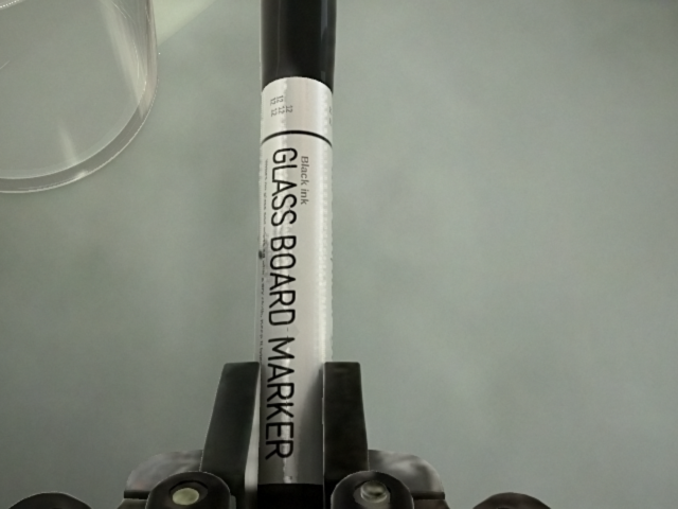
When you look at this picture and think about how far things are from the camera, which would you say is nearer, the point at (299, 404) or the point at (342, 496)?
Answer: point at (342, 496)
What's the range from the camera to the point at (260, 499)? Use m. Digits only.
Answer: 0.161
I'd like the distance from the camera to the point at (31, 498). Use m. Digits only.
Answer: 0.127
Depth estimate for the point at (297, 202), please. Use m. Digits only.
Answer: 0.180
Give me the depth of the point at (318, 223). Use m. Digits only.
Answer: 0.180
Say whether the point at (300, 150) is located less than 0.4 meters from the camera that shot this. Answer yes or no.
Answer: Yes
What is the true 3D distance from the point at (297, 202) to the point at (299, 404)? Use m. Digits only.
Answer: 0.041
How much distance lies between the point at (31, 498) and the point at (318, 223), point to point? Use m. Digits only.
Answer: 0.078
